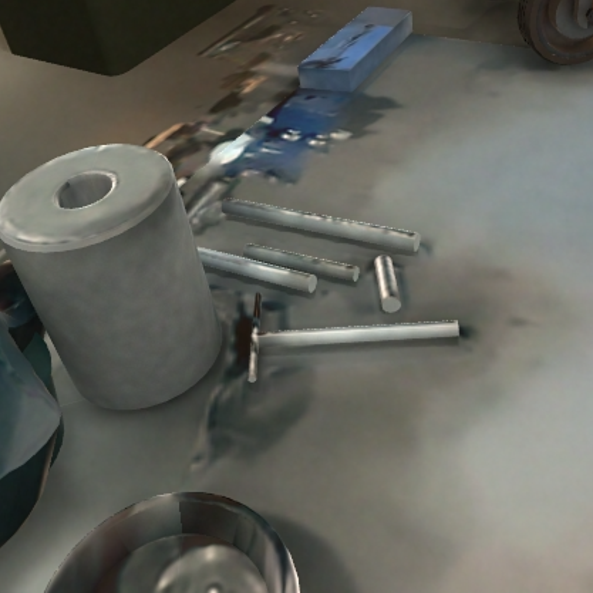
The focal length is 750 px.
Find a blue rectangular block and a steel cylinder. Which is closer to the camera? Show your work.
Blue rectangular block: at (374, 36), depth ≈ 125.8 cm
Steel cylinder: at (90, 250), depth ≈ 63.9 cm
Depths: 63.9 < 125.8
Closer: steel cylinder
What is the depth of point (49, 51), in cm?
148.5
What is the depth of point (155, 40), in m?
1.455
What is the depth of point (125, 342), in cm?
70.7
